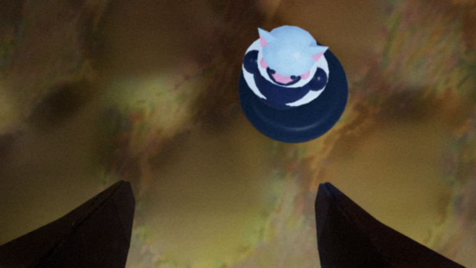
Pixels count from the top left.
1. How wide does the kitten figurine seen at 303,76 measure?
3.2 cm.
